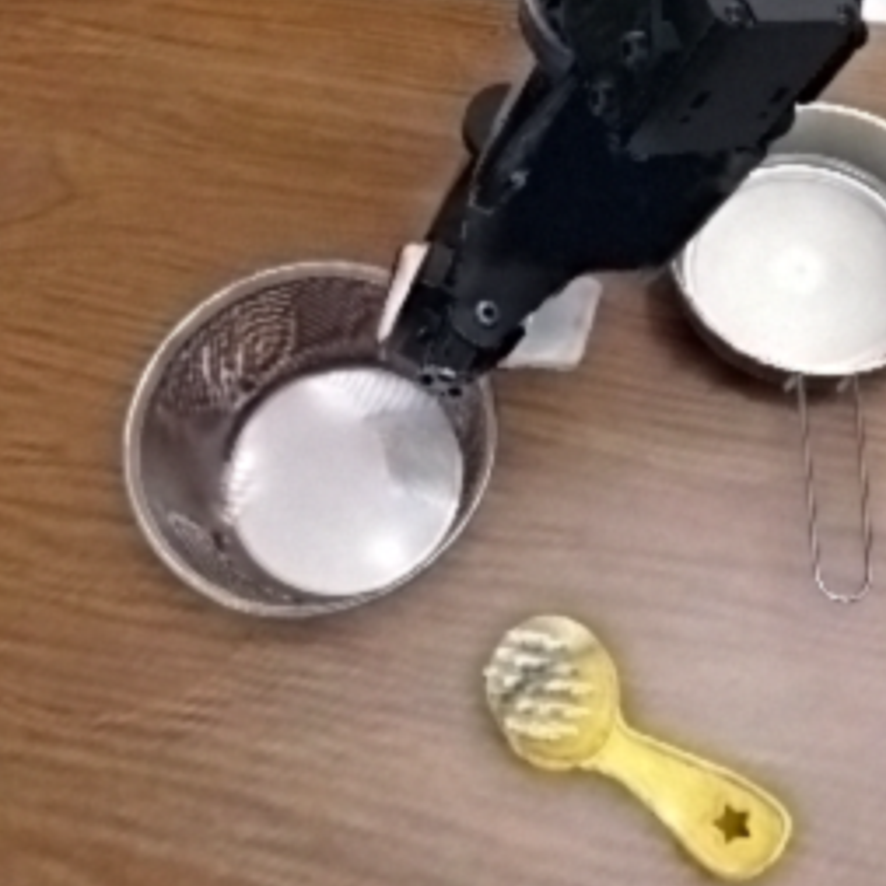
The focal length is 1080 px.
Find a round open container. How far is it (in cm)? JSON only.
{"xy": [327, 516], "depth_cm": 36.8}
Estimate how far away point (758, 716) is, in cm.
34.3
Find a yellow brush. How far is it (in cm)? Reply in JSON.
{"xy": [572, 677], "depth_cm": 34.1}
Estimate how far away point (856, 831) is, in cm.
33.1
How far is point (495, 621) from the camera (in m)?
0.356
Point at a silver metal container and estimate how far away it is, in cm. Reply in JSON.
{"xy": [842, 274], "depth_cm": 38.7}
